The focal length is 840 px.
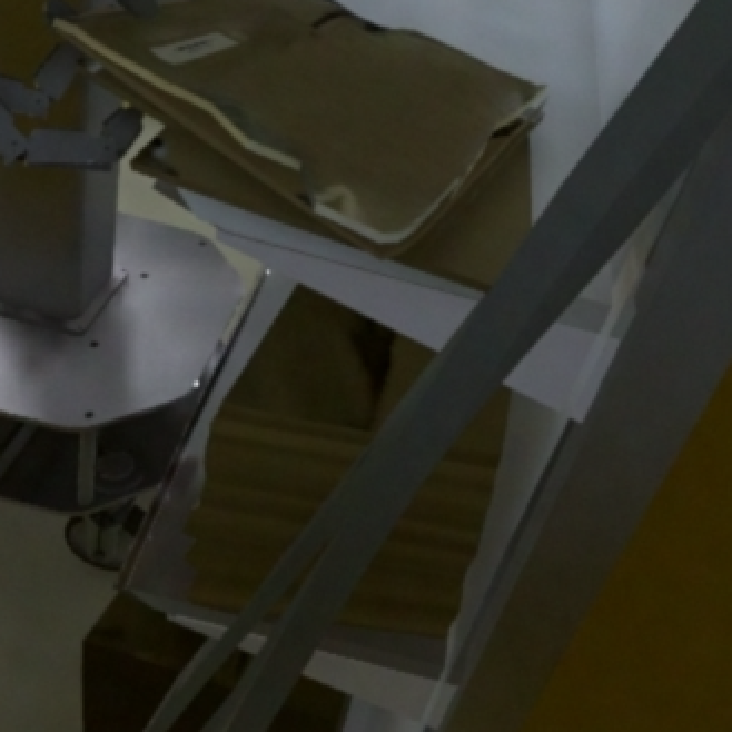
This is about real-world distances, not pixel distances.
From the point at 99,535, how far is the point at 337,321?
90.8 cm

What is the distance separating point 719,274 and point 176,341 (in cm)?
105.1

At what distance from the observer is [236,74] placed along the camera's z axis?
1.686 feet

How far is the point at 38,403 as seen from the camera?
4.035ft

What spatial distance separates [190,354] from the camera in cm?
135.5

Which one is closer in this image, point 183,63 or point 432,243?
point 432,243

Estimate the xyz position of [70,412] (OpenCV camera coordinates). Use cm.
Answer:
(-40.1, 5.4, 122.9)

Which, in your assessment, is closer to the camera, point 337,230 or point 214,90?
point 337,230

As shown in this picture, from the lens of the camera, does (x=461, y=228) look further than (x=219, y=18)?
No

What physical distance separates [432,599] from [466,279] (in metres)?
0.344

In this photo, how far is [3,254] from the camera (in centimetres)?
128.1

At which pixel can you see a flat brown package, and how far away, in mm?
(392, 103), 531 mm

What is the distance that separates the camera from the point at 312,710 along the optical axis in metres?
0.919

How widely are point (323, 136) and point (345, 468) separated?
0.791ft

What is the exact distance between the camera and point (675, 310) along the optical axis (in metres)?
0.457

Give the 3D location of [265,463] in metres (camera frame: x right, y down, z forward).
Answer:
(-0.068, 0.064, 0.620)

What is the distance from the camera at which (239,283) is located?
1.507 metres

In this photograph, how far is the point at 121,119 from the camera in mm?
533
